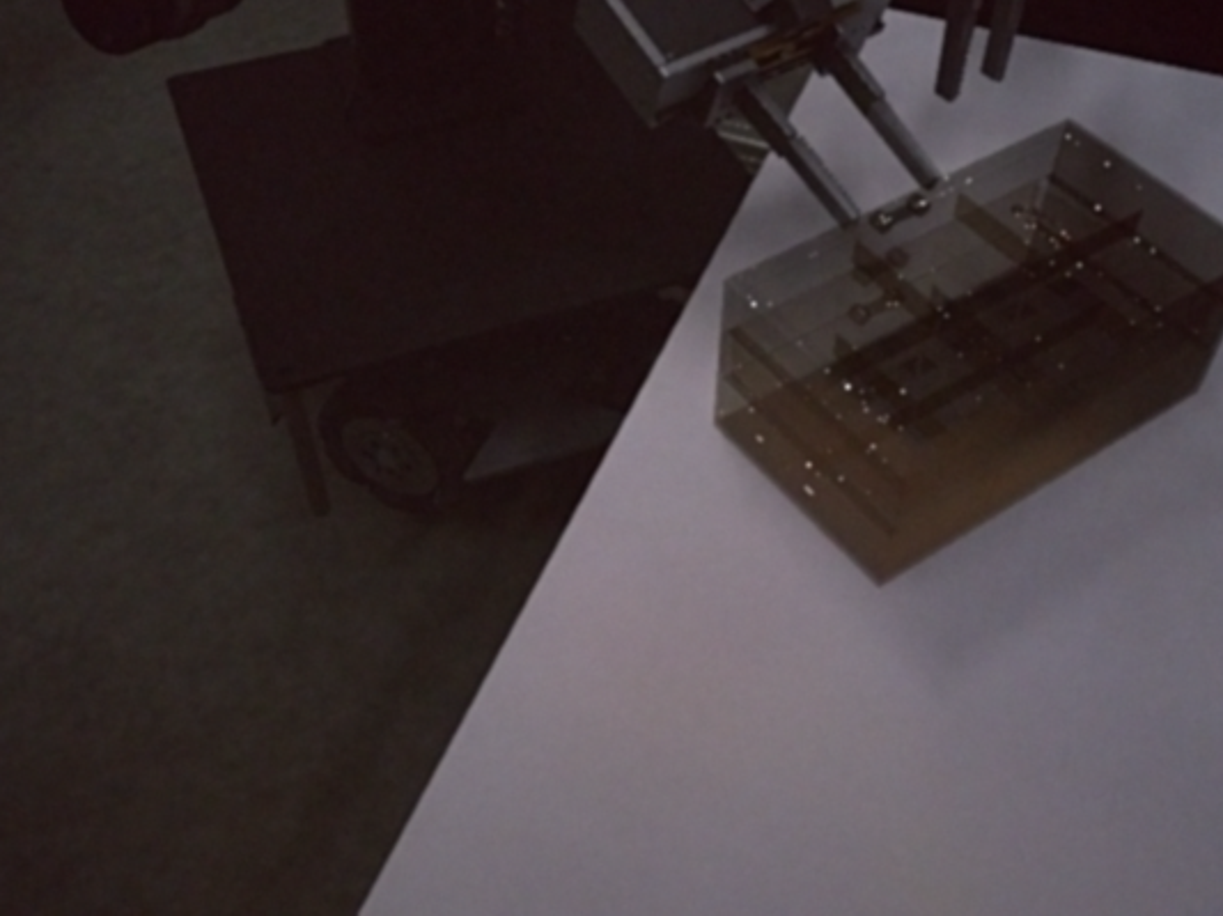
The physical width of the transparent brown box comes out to 6.5 in.
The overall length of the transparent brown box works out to 10.2 in.
